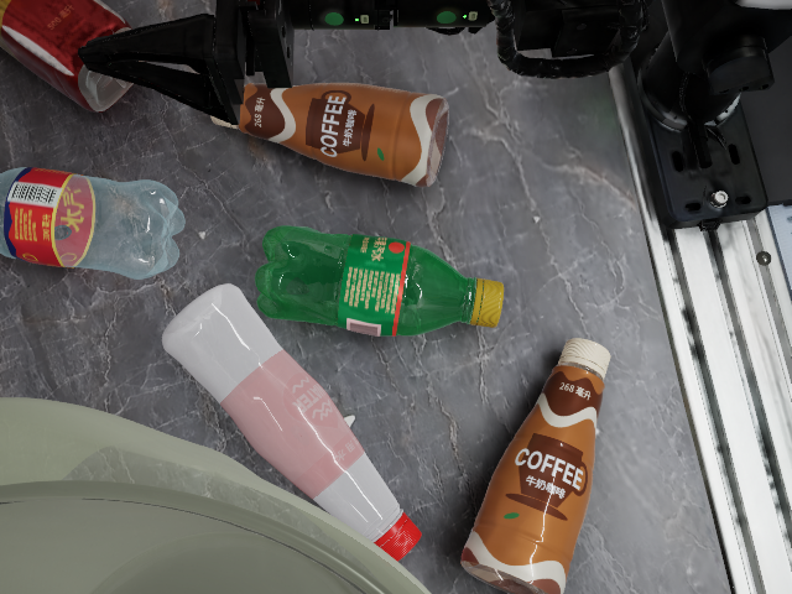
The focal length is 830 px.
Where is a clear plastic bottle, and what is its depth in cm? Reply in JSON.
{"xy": [34, 212], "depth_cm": 50.8}
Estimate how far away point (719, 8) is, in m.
0.446
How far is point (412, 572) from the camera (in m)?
0.519
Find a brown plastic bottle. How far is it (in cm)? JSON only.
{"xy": [535, 501], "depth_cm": 47.4}
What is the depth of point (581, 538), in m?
0.529
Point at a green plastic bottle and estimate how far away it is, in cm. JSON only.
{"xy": [343, 292], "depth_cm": 50.6}
